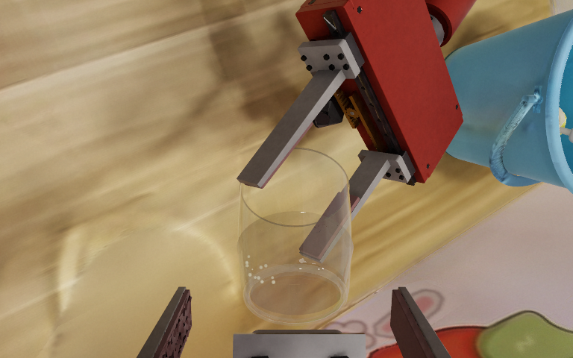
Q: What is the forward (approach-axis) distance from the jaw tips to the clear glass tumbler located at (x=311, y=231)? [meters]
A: 0.031m
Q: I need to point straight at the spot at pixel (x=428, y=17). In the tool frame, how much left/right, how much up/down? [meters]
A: Right: 0.099m, then up: 0.146m
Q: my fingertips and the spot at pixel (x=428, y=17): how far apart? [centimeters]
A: 23.0cm
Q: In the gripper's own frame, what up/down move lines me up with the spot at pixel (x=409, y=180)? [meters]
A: Up: 0.023m
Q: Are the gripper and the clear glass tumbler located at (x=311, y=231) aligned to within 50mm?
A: Yes
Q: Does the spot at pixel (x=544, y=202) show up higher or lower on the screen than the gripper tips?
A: Higher
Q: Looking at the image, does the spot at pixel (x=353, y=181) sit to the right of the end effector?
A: Yes
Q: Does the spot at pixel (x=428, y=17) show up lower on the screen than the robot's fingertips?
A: No
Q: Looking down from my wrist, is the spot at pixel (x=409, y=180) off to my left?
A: No
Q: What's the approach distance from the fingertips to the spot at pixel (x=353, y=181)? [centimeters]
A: 13.6cm
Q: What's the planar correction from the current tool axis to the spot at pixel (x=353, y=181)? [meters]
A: Right: 0.048m, then up: 0.028m
